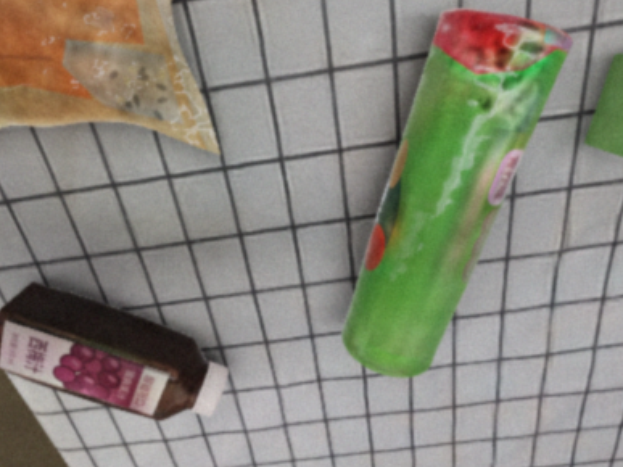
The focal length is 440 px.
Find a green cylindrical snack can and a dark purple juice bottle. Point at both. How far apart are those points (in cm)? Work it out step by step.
Green cylindrical snack can: pixel (445, 155), depth ~ 22.5 cm
Dark purple juice bottle: pixel (152, 358), depth ~ 30.7 cm
Offset across the image ~ 21.4 cm
Depth offset = 30.7 - 22.5 = 8.2 cm
Distance = sqrt(offset across the image**2 + depth offset**2) = sqrt(21.4**2 + 8.2**2) = 22.9 cm
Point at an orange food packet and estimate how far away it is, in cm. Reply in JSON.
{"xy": [7, 44], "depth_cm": 22.9}
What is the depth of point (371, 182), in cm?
29.5
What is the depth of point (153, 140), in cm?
28.2
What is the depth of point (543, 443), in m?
0.414
